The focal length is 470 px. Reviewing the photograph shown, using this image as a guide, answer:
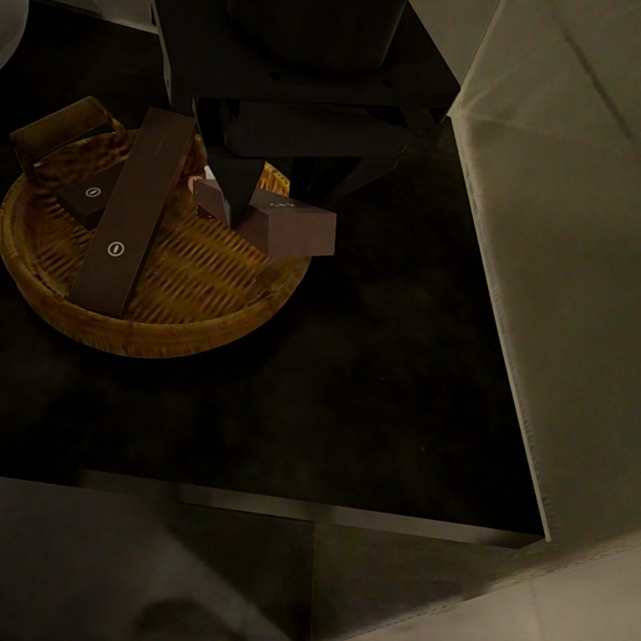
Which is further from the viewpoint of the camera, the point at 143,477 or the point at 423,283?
the point at 423,283

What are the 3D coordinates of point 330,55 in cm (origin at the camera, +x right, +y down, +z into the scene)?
(0.3, -8.2, 14.6)

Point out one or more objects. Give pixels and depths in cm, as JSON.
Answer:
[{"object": "long dark brown box", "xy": [118, 250], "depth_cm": 31.7}]

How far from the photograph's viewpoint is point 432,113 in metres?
0.180

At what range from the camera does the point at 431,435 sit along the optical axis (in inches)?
12.38

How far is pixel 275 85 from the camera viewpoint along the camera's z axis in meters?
0.144

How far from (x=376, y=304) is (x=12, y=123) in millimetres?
356

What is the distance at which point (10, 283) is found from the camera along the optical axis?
1.040 ft

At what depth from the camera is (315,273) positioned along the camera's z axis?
15.06 inches

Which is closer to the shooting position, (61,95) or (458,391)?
(458,391)

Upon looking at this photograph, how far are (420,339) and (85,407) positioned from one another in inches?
9.22

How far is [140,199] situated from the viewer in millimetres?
341

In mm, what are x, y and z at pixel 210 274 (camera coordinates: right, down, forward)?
(-81, -34, 349)

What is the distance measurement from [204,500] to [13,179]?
29.6cm

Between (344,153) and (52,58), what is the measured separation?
18.68 inches

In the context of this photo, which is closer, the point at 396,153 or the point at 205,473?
the point at 396,153

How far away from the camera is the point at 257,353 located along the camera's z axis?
0.325 metres

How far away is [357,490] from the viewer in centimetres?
28.1
